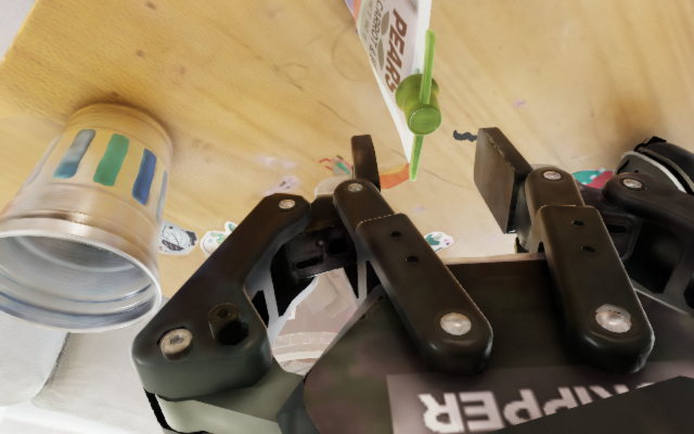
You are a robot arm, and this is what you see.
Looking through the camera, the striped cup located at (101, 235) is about 0.225 m away.
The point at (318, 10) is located 0.144 m from the end effector's fingertips.
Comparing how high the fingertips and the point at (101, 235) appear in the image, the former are higher.
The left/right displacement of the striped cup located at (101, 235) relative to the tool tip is 0.147 m left.
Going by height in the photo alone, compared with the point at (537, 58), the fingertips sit lower.
